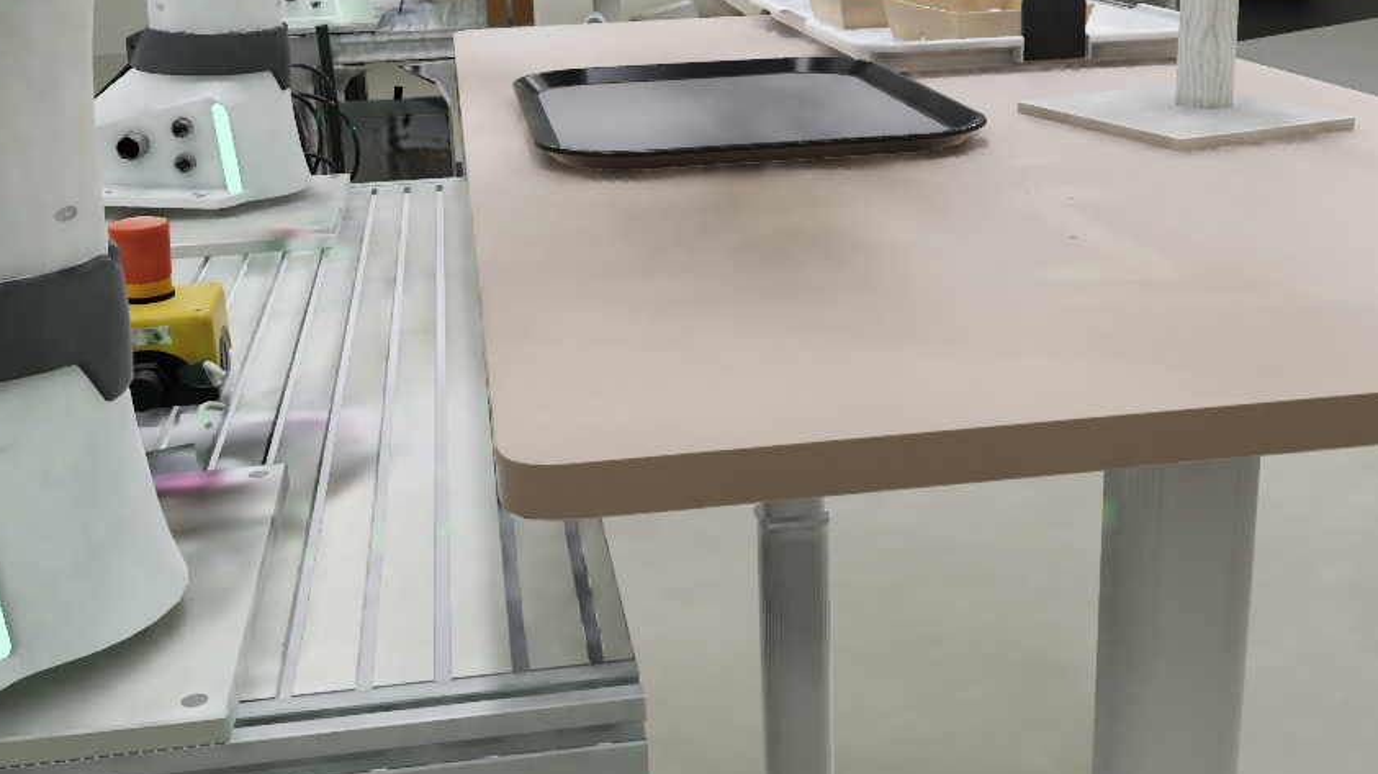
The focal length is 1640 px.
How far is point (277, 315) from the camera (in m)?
1.129
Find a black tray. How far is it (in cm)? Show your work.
Location: (655, 131)
Endpoints: (525, 123), (955, 100)
Apparent span = √((955 − 525)² + (123 − 100)²) = 431 px
True span ≈ 27.1 cm
Distance = focal length × true span ÷ apparent span = 1640 × 27.1 ÷ 431 = 103.1 cm
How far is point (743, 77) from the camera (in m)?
1.221
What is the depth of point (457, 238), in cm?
133.2
